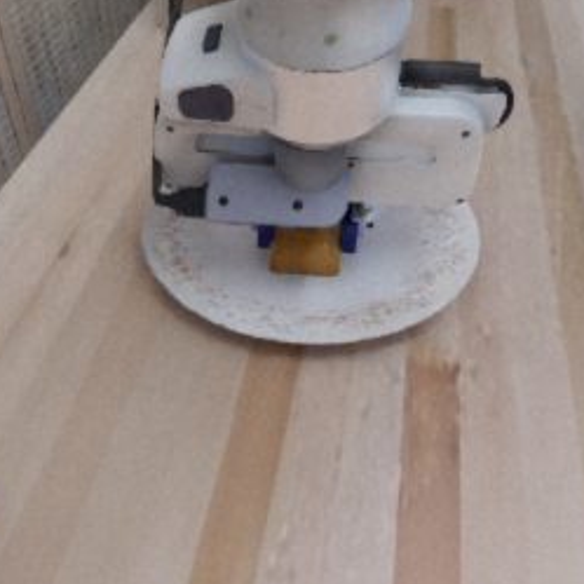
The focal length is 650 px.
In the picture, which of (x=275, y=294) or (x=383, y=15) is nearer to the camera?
(x=383, y=15)

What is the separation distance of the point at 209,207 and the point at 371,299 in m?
0.14

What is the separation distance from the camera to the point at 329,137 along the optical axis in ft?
1.17

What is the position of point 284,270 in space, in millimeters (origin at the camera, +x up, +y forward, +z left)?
(15, 481, 6)

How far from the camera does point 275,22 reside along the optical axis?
0.31 metres

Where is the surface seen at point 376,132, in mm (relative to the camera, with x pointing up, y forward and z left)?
(89, 385, -46)

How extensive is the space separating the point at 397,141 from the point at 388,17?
84 mm

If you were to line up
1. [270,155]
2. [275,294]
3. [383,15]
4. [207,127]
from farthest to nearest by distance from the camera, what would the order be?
[275,294]
[270,155]
[207,127]
[383,15]

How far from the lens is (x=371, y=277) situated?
0.49m

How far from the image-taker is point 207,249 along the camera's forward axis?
1.643 ft

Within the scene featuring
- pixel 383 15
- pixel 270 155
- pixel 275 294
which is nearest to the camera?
pixel 383 15

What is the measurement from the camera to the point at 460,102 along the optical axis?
380 millimetres

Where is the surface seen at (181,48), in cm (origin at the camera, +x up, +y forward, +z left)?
(13.2, 36.5, 6.2)

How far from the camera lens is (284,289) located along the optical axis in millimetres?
473

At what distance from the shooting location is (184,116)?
36.3 centimetres

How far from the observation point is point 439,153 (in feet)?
1.30

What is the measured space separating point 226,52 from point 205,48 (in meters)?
0.01

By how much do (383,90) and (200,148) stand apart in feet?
0.39

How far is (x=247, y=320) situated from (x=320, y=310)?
0.05 m

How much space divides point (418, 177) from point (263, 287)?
13.3 cm

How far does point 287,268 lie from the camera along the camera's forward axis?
1.574 feet

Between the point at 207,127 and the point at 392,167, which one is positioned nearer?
the point at 207,127
